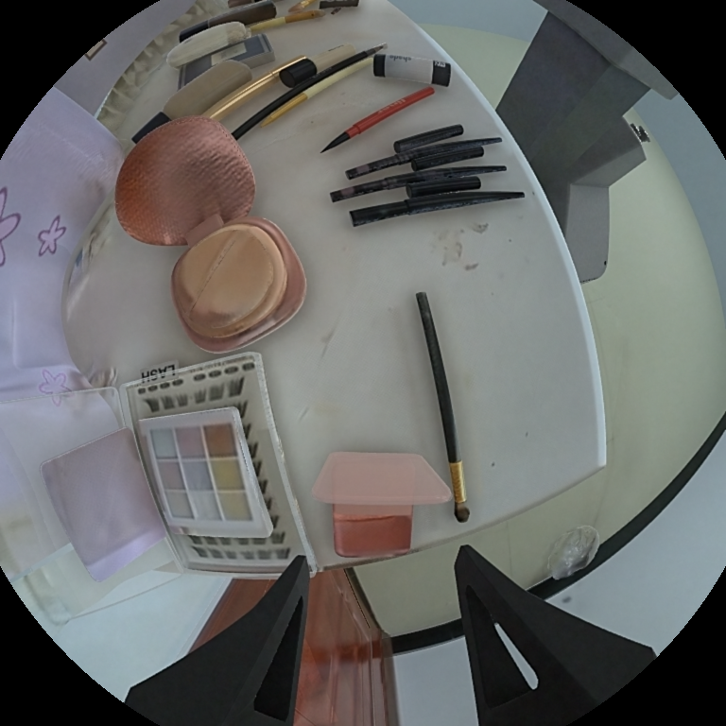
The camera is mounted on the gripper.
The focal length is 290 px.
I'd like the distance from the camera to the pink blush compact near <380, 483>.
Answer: 3.6 in
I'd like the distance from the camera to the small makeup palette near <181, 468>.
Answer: 5.2 in
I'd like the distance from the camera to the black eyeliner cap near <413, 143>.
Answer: 5.6 in
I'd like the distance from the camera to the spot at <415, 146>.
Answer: 5.7 in
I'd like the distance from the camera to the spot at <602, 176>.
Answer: 14.4 in
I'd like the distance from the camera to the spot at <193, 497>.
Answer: 5.2 in
